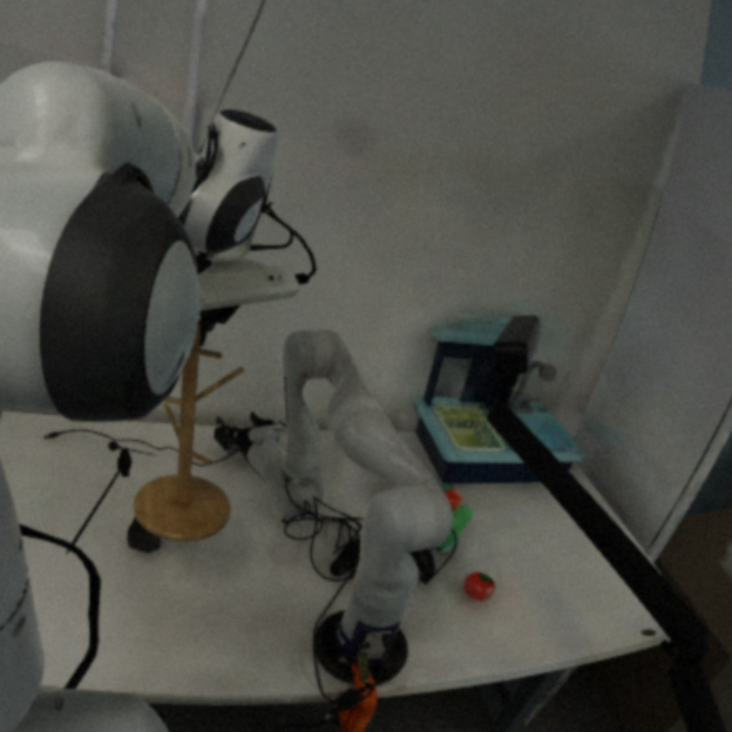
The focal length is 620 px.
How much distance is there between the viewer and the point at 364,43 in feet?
3.89

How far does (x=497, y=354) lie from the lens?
0.57m

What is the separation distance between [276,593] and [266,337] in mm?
612

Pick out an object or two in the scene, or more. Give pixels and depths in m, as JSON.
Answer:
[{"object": "wooden mug tree", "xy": [178, 510], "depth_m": 0.982}]

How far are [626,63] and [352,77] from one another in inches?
28.73

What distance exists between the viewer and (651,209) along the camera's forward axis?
158.3 centimetres

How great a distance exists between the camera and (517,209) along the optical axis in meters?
1.47

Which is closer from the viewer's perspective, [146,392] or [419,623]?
[146,392]

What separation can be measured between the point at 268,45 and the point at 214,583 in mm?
1049

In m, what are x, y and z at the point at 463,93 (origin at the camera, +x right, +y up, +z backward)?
(0.237, 0.596, -1.294)

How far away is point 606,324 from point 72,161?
1676mm

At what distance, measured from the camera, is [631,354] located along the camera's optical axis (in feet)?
5.27

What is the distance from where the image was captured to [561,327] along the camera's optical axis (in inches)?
65.90

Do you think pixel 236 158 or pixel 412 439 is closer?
pixel 236 158

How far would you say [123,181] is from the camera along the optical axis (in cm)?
25.2

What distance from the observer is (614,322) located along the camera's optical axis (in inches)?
67.87

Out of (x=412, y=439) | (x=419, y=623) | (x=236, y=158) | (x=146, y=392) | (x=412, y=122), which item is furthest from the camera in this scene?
(x=412, y=439)

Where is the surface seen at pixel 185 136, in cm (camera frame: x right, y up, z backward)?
(-11.9, 15.4, -38.6)
